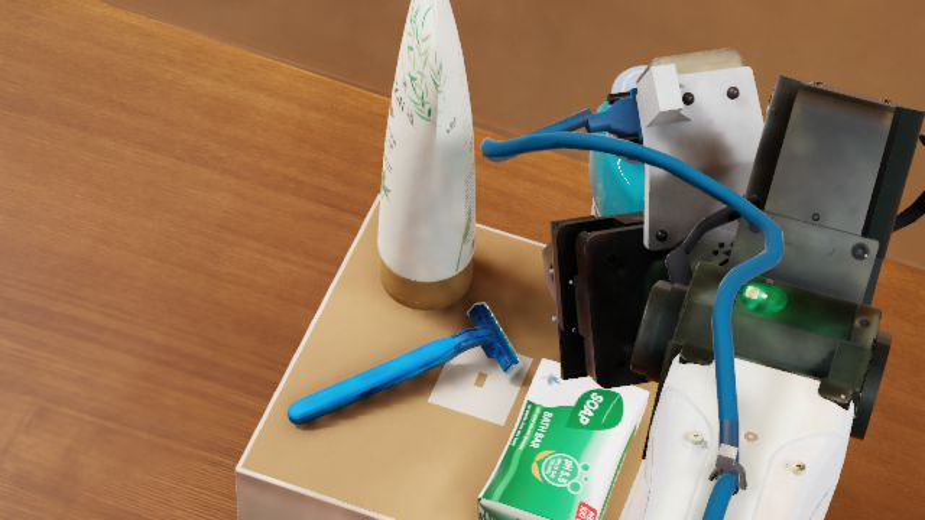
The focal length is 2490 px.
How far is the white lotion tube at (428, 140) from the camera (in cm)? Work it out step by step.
Physical size ≈ 4.1 cm
Edge pixels: (386, 140), (473, 140)
Size in pixels = 473 − 386 = 87 px
Distance = focal length × physical size ÷ size in pixels = 2490 × 4.1 ÷ 87 = 117.3 cm
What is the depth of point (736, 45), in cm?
132.3
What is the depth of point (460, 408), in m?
1.203
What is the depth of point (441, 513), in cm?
116.5
